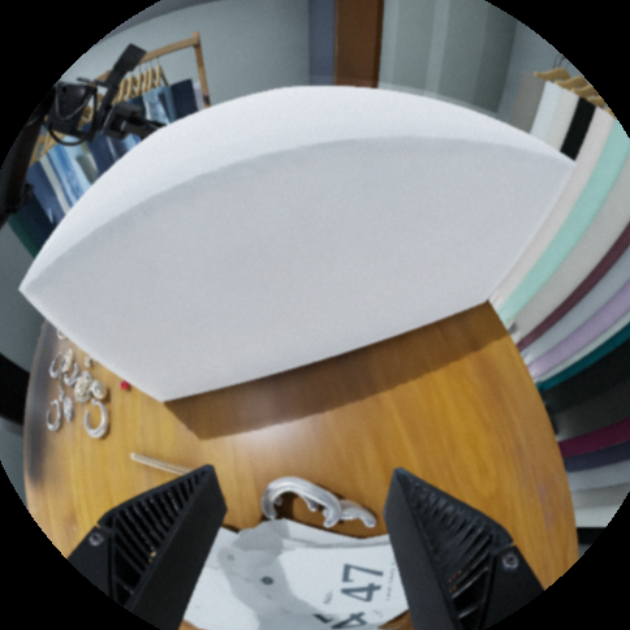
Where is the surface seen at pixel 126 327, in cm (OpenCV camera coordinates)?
(-7.6, 0.5, 7.8)

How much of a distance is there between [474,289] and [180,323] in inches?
7.32

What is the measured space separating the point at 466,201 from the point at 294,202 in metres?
0.071

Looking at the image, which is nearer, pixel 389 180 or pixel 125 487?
pixel 389 180

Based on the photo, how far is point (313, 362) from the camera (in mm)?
164

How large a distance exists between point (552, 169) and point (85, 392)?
0.369 metres

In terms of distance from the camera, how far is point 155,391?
129 millimetres

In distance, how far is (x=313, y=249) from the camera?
0.080m

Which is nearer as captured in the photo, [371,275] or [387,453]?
[371,275]

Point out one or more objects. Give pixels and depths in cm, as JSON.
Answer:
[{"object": "white box", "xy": [202, 303], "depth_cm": 8.4}, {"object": "white tag", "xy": [376, 585], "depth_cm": 6.4}, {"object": "silver hoop", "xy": [96, 434], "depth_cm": 12.1}]

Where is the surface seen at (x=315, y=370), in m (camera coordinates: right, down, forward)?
(0.000, 0.037, 0.161)

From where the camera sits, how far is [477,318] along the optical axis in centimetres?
17.9

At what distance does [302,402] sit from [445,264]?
0.387 ft

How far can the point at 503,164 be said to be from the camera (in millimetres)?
65

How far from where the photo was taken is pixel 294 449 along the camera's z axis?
132mm

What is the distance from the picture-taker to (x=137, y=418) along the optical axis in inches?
5.44

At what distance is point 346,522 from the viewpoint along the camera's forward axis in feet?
0.346

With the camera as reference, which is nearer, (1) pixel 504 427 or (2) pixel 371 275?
(2) pixel 371 275
